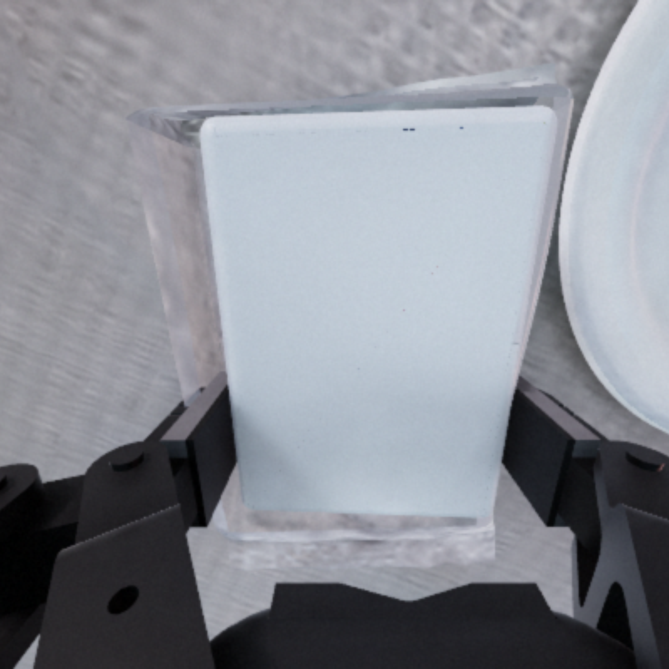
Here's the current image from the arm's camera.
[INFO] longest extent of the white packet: 149 mm
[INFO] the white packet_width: 86 mm
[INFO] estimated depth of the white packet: 72 mm
